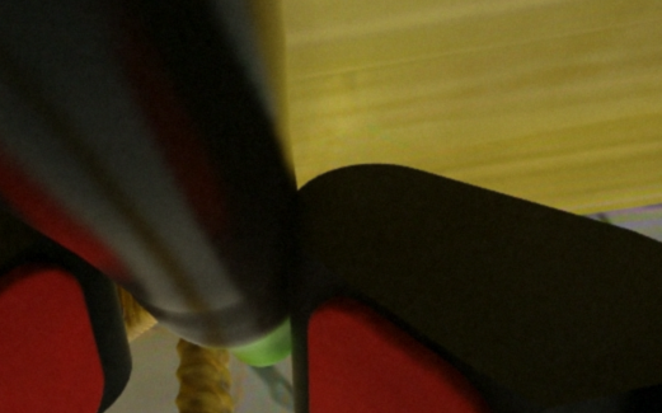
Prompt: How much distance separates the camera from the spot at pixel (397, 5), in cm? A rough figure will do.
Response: 26cm

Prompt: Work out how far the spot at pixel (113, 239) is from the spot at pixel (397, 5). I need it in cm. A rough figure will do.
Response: 21cm

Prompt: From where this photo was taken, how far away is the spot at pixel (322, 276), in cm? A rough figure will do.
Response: 10cm

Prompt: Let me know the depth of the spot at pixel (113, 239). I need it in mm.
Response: 75mm

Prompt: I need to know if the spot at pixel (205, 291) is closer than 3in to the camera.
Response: nope

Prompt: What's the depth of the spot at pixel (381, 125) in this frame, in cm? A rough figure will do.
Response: 32cm

